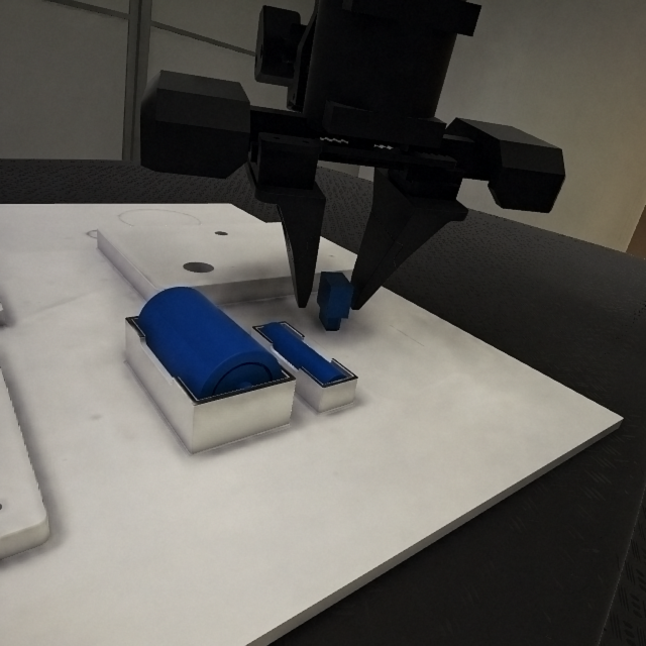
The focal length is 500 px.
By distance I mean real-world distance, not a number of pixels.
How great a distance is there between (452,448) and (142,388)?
0.120 metres

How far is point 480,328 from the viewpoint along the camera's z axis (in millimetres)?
314

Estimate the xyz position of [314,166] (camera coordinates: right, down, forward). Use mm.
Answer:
(-4, -65, 207)

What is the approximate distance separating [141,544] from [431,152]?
0.197 meters

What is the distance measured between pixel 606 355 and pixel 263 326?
0.217 meters

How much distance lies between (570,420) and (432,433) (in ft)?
0.230

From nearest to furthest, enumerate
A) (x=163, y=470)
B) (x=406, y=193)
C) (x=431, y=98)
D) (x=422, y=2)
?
1. (x=163, y=470)
2. (x=422, y=2)
3. (x=431, y=98)
4. (x=406, y=193)

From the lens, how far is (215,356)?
0.531ft

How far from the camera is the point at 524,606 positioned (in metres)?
0.136

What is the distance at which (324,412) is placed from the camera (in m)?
0.195

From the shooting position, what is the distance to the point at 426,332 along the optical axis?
28.0 centimetres

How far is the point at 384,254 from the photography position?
24.2 centimetres

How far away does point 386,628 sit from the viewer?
0.126 m

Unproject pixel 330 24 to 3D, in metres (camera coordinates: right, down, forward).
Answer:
(0.003, -0.112, 0.188)

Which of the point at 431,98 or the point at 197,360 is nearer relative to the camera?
the point at 197,360

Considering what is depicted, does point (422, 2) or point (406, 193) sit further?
point (406, 193)

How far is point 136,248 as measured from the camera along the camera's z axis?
0.292 metres
